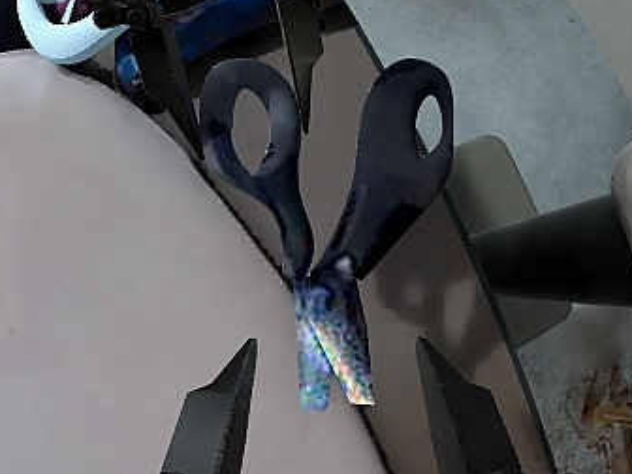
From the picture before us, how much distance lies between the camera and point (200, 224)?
28.2 cm

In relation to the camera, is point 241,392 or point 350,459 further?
point 350,459

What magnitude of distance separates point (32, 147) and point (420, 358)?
1.074 ft

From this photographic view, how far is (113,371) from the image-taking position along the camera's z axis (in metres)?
0.275

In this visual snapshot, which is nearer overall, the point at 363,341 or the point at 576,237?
the point at 363,341

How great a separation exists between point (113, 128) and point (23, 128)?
9.3cm

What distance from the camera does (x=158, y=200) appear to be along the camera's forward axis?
0.928 ft

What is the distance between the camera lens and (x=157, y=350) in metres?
0.276

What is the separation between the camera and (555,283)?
0.449 meters

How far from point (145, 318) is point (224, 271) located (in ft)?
0.222

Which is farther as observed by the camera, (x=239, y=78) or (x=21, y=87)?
(x=21, y=87)

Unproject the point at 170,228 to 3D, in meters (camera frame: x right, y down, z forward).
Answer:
(-0.101, -0.005, 0.281)

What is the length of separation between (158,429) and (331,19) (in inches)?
13.74

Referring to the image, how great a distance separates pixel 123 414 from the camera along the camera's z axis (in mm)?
273

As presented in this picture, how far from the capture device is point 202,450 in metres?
0.085

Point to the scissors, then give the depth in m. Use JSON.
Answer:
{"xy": [371, 228], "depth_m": 0.163}

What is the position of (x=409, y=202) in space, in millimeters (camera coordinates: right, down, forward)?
(36, -14, 162)

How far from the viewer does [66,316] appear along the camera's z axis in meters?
0.277
